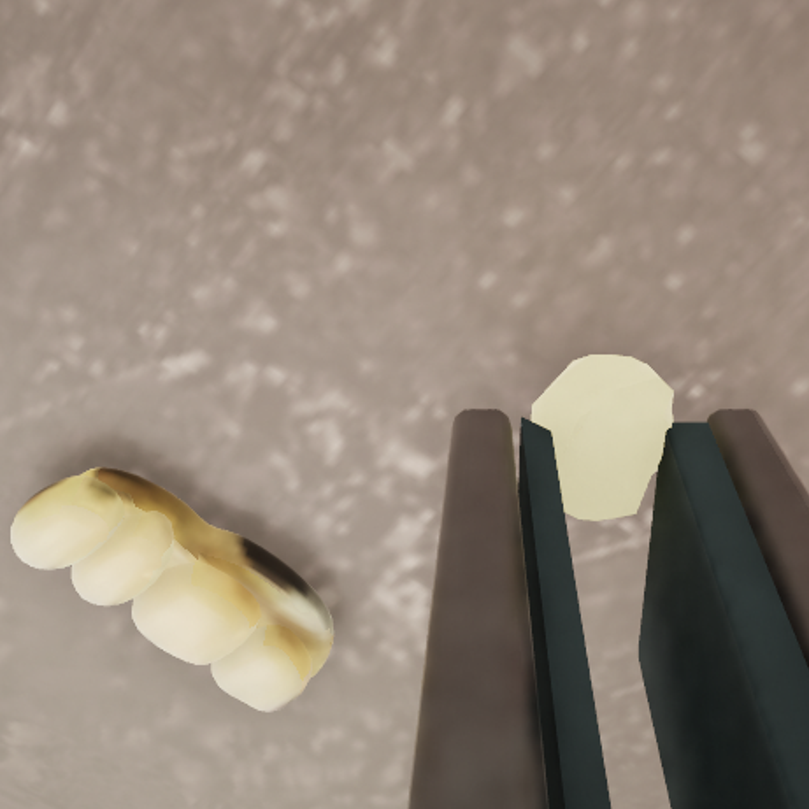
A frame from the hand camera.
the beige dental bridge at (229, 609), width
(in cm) 1.3 centimetres.
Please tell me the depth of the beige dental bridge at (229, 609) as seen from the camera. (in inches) 4.2 inches.
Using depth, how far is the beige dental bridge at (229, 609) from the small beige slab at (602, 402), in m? 0.053 metres.
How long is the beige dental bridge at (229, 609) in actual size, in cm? 3.5 centimetres.
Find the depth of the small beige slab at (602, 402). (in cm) 7.2 centimetres.
